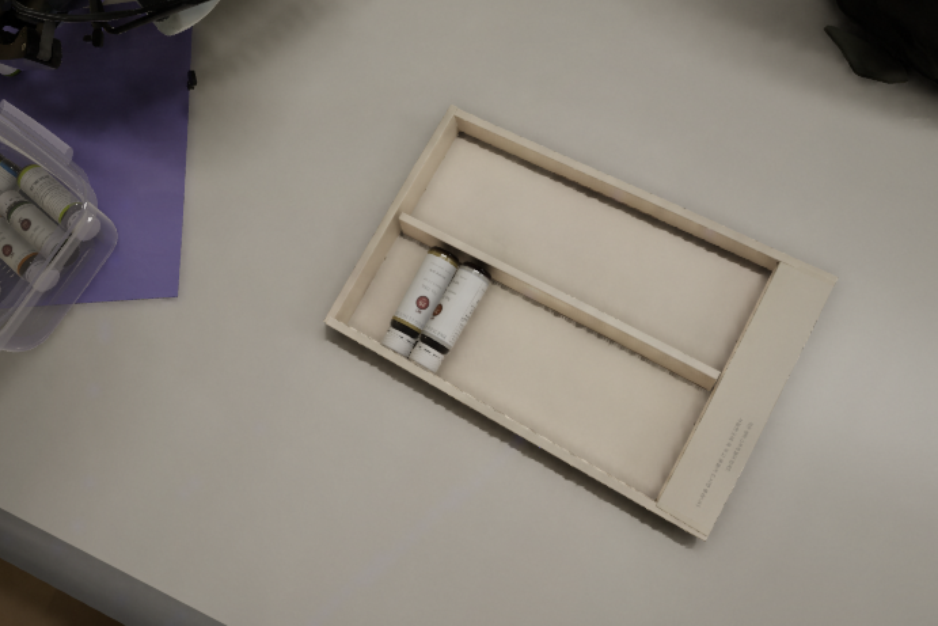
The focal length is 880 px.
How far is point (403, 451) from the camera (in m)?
0.607
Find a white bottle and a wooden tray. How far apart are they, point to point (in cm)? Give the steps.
White bottle: pixel (421, 300), depth ≈ 60.3 cm
Wooden tray: pixel (570, 314), depth ≈ 59.6 cm
Difference across the image ≈ 10.1 cm
Depth difference = 60.3 - 59.6 = 0.7 cm
Straight-line distance = √(difference across the image² + depth difference²) = √(10.1² + 0.7²) = 10.1 cm
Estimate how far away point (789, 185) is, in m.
0.597
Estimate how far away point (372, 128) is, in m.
0.672
